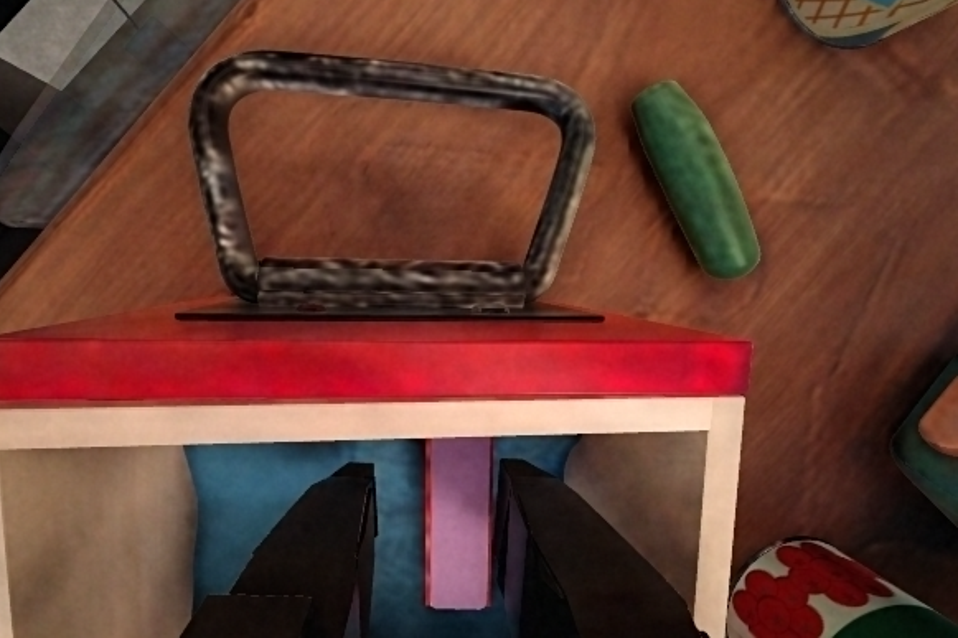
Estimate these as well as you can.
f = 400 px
Measured along its longest side, the green cucumber is about 7.1 cm.
Of the drawer at (38,562) and the green cucumber, the lower depth value goes to the drawer.
